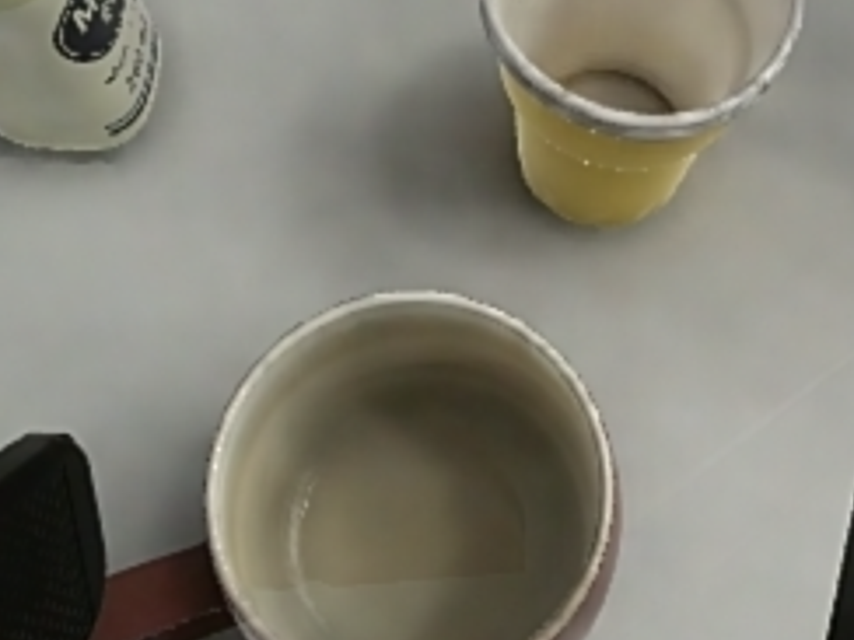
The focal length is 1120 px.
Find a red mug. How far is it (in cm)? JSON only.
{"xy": [477, 501], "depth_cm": 29.5}
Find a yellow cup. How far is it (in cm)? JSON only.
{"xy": [666, 12], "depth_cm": 30.4}
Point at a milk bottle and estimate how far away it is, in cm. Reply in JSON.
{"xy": [12, 8], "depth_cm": 25.8}
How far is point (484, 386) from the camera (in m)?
0.297
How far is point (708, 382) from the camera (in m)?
0.312
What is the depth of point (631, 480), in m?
0.303
